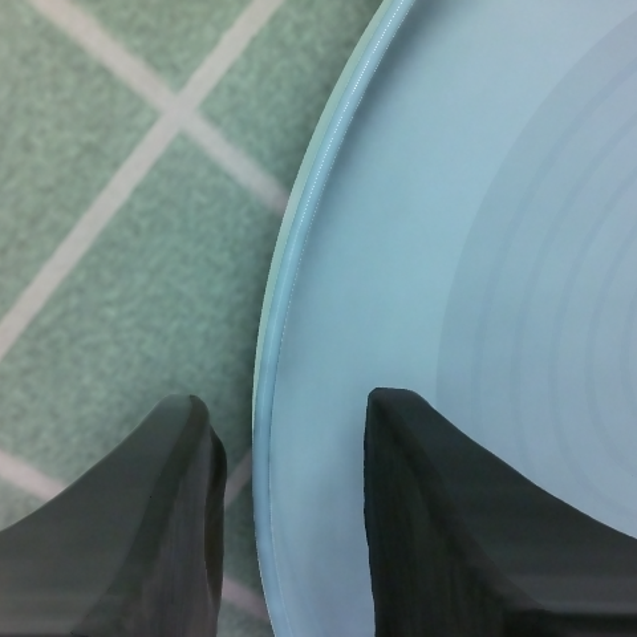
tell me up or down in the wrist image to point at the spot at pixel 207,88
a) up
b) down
a)
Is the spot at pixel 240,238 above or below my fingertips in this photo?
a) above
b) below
a)
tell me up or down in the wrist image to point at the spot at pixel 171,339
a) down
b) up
b)
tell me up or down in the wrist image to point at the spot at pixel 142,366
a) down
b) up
b)
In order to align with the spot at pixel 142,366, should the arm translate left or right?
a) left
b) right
a)
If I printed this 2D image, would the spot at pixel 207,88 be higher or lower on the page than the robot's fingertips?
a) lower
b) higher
b)
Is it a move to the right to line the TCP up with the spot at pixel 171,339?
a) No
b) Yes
a)
